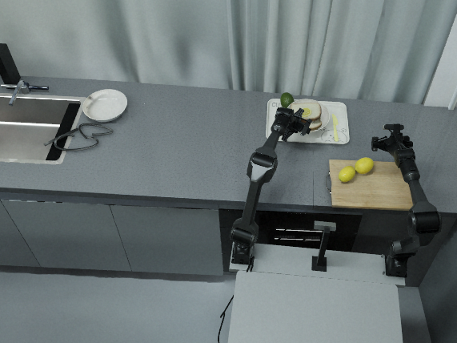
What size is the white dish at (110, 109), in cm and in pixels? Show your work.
Physical size ~ 19.3 cm
Edges: (82, 105), (126, 105)
Size in the image = 126 - 82 = 44 px
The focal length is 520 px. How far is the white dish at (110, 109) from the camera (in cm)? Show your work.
Distance from the camera = focal length * physical size / size in the image = 520 * 19.3 / 44 = 228.1 cm
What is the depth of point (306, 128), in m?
2.138
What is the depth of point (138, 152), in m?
2.255
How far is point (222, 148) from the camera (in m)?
2.284
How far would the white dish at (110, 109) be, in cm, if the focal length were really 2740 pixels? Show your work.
Distance from the camera = focal length * physical size / size in the image = 2740 * 19.3 / 44 = 1201.9 cm
